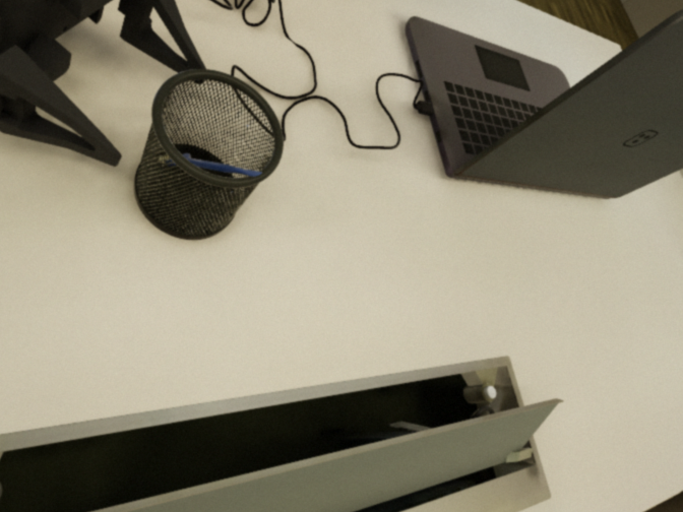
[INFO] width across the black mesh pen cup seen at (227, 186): 3.4 inches.
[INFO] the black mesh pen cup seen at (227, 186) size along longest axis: 4.9 inches.
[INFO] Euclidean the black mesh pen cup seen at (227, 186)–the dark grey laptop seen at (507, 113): 19.9 inches.
